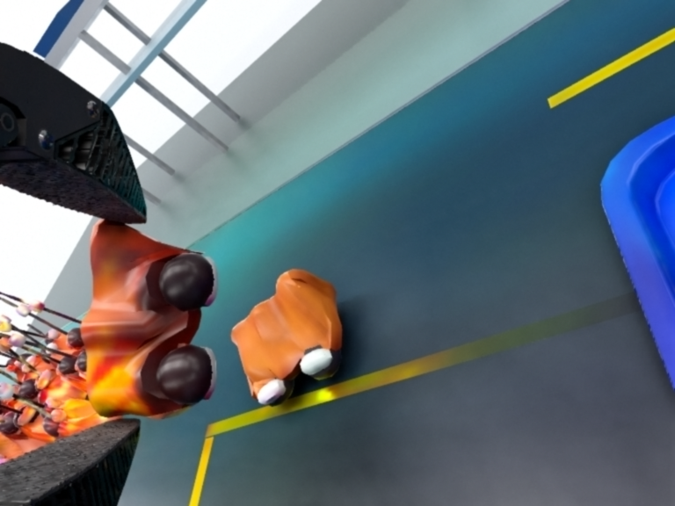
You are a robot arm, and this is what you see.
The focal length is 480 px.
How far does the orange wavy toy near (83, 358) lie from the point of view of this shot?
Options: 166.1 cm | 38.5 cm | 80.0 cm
38.5 cm
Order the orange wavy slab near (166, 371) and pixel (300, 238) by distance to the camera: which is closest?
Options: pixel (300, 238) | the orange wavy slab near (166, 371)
the orange wavy slab near (166, 371)
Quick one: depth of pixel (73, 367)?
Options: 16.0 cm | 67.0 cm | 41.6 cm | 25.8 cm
41.6 cm
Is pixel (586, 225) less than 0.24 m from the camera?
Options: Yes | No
Yes
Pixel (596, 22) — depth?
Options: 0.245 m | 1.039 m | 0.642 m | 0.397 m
0.245 m
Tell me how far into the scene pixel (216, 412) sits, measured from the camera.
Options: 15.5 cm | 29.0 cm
29.0 cm
